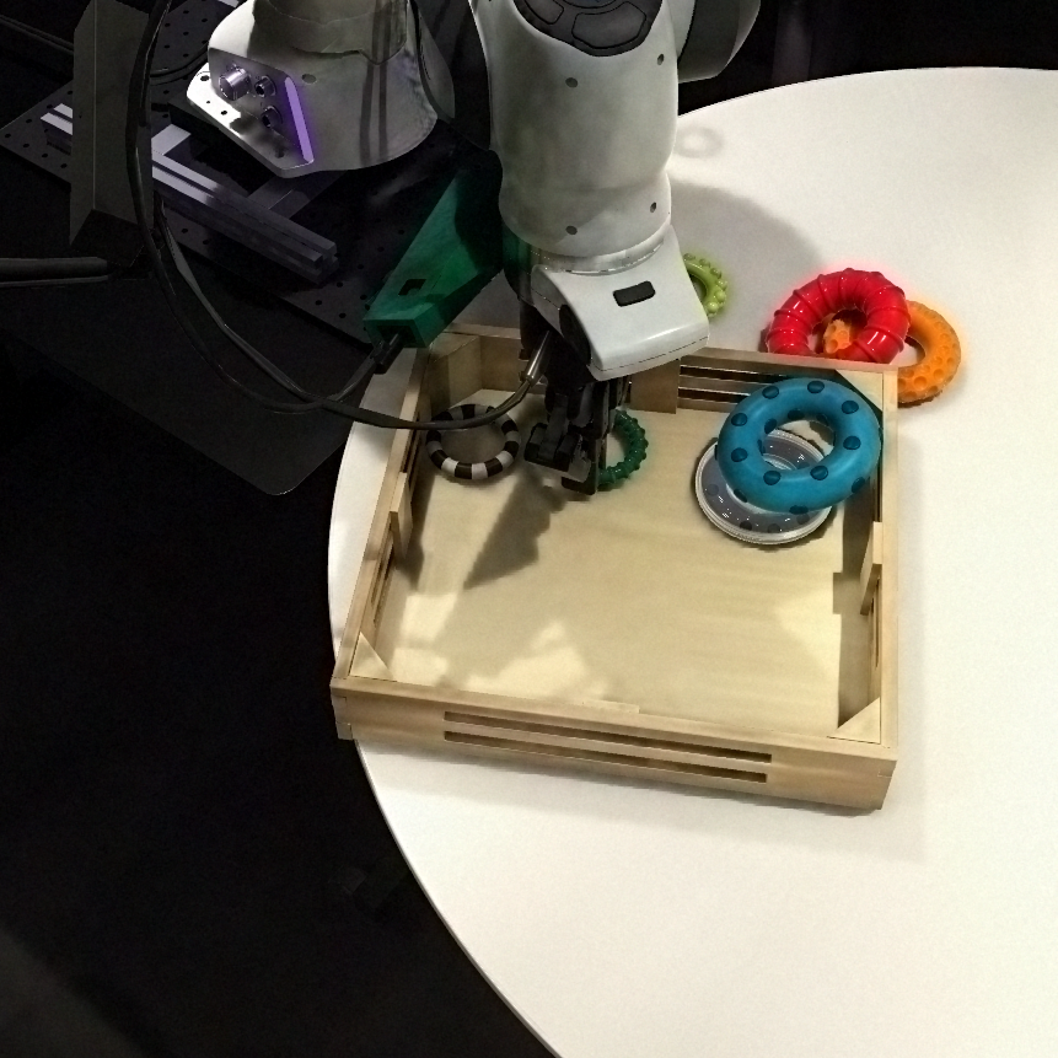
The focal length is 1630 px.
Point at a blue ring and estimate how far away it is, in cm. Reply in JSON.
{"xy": [767, 494], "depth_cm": 95.8}
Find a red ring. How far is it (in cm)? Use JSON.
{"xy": [891, 338], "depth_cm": 102.9}
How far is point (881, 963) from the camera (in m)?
0.82
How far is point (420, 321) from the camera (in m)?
0.86
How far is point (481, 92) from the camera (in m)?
0.81
